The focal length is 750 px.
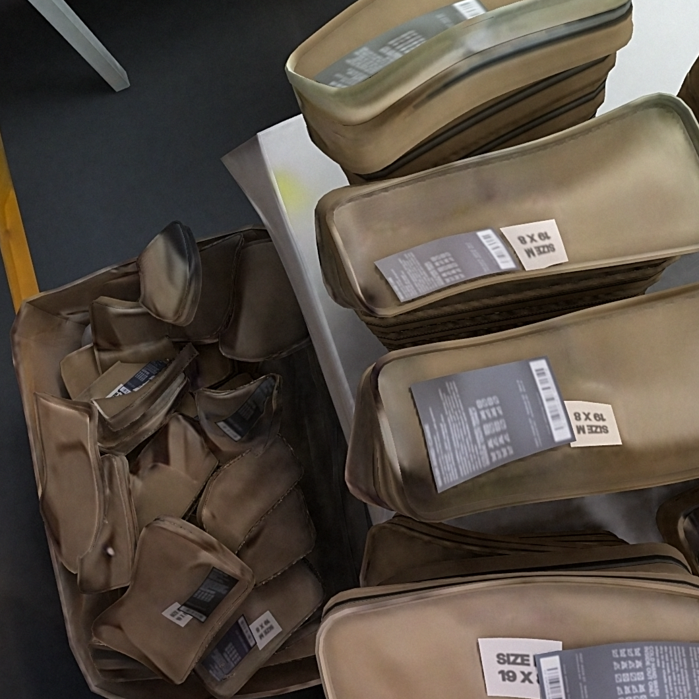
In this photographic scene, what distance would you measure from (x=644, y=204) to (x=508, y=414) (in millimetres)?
123

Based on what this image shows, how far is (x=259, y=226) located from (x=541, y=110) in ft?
2.104

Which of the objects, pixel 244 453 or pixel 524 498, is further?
pixel 244 453

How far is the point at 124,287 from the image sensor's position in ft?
3.889

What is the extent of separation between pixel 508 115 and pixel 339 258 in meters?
0.154

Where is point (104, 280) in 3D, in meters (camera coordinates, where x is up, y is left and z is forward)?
(0.106, 0.375, 1.140)

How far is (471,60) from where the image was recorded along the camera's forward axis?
1.370 ft

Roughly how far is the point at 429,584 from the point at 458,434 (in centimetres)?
8.1

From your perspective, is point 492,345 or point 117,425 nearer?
point 492,345

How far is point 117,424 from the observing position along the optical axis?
3.259 ft

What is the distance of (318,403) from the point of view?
3.766ft

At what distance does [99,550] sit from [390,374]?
2.513 feet

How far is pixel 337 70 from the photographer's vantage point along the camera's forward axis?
0.413 metres

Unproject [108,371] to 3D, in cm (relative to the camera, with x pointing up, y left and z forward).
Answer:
(-3.3, 36.1, 111.7)

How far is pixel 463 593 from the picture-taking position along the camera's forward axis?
0.352 meters

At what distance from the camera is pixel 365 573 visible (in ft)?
1.523

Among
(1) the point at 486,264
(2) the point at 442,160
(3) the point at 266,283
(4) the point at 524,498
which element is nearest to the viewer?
(4) the point at 524,498

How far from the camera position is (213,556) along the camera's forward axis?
900 mm

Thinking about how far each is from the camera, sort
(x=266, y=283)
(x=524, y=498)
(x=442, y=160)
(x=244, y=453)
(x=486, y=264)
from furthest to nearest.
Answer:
(x=266, y=283), (x=244, y=453), (x=442, y=160), (x=486, y=264), (x=524, y=498)

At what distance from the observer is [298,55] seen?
0.431 m

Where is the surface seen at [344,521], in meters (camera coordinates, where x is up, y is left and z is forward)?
(-0.234, 0.007, 1.015)

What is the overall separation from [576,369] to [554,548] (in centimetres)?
16.4
